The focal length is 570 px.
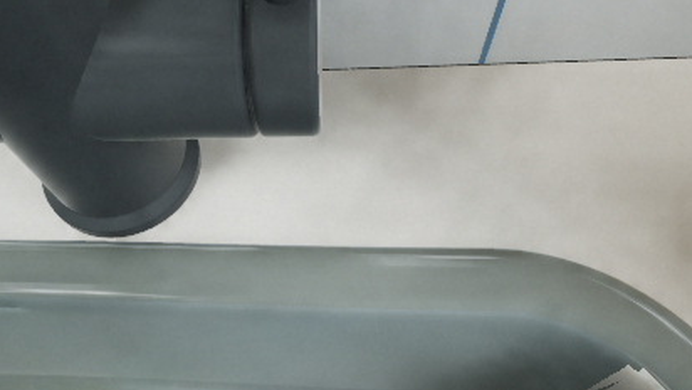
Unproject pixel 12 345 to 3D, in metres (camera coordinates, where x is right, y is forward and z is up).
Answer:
(-0.084, 0.135, -0.038)

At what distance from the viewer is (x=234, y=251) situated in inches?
4.52

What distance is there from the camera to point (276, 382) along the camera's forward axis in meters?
0.157

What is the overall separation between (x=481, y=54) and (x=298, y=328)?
0.252 ft

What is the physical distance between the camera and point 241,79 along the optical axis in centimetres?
8.4

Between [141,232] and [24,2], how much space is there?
63 mm

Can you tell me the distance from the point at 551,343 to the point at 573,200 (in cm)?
3.0

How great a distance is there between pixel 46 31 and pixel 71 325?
0.239ft

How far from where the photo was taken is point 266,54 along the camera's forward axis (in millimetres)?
82

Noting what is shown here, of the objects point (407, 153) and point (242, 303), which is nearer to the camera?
point (242, 303)

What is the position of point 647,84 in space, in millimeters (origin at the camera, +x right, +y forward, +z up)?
(68, 140, 25)

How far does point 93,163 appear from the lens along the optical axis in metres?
0.099

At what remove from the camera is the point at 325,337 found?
0.401ft

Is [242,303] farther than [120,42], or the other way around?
[242,303]

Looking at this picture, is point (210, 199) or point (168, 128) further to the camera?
point (210, 199)

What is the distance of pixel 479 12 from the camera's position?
12.8 centimetres

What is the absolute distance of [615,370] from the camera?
0.111 meters
